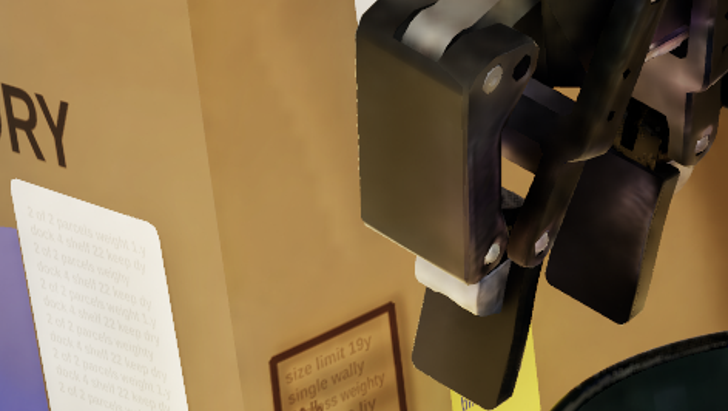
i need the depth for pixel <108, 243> 100.5 cm
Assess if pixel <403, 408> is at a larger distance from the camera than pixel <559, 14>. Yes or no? yes
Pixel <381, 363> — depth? 101.5 cm
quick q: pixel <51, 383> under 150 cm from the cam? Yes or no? yes
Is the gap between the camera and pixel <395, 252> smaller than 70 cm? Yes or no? no
